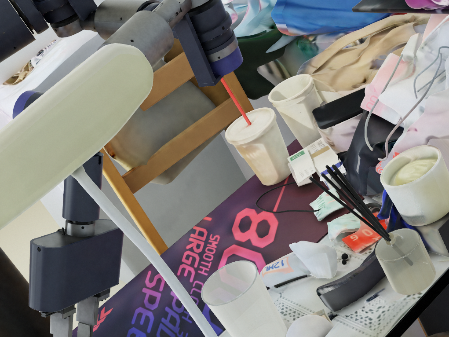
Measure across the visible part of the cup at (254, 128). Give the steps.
Actual span ~ 9.7 cm
Edge pixels: (225, 138), (276, 121)
Span in the image = sqrt((276 - 225)**2 + (138 - 121)**2) = 54 px
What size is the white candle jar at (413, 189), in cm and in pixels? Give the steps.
Actual span ~ 8.7 cm
Edge pixels: (393, 202), (447, 169)
Span in the image = sqrt((447 - 393)**2 + (202 - 169)**2) = 63 px
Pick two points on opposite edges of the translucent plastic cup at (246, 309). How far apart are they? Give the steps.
Actual span ~ 7.7 cm
Edge pixels: (220, 322), (271, 298)
Span in the image = sqrt((271 - 220)**2 + (322 - 298)**2) = 56 px
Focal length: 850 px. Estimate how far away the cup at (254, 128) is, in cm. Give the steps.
Distance = focal length * actual span / span in the image = 850 * 9.7 / 54 = 152.7 cm
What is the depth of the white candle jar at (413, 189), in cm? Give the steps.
Distance = focal length * actual span / span in the image = 850 * 8.7 / 63 = 117.4 cm
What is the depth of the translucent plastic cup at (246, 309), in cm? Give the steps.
Distance = focal length * actual span / span in the image = 850 * 7.7 / 56 = 116.9 cm
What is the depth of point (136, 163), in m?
2.005
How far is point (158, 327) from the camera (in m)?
1.355
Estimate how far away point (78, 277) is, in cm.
106.3
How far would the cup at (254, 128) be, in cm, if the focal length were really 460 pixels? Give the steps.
Distance = focal length * actual span / span in the image = 460 * 9.7 / 54 = 82.6 cm
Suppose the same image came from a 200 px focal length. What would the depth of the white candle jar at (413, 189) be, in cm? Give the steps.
Distance = focal length * actual span / span in the image = 200 * 8.7 / 63 = 27.6 cm
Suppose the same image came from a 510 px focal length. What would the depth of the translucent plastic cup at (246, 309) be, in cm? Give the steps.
Distance = focal length * actual span / span in the image = 510 * 7.7 / 56 = 70.1 cm
